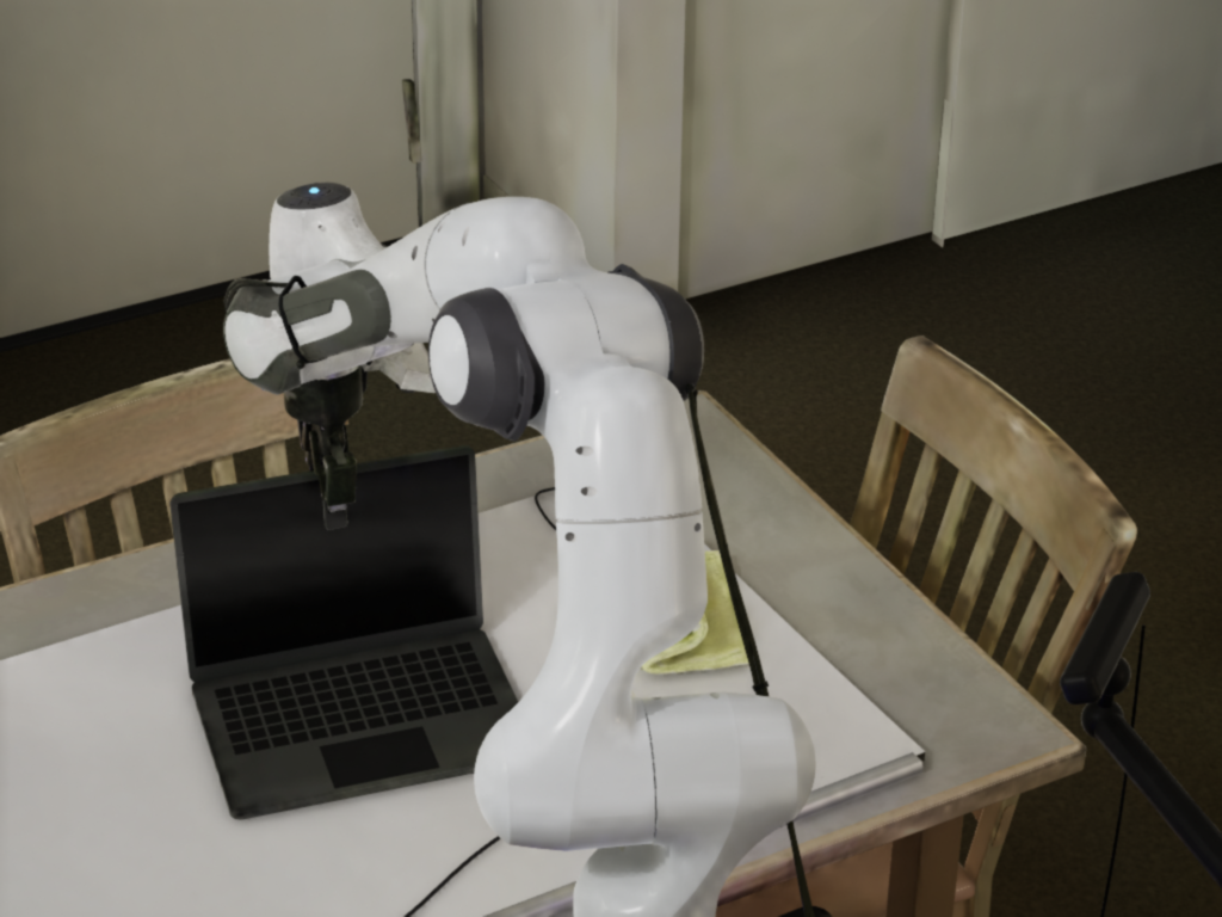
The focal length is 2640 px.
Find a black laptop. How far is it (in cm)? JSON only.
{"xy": [382, 678], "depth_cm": 266.5}
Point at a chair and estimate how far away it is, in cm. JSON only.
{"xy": [1049, 474], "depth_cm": 281.1}
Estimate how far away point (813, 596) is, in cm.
281.7
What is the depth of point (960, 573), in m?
4.150
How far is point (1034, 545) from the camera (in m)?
2.843
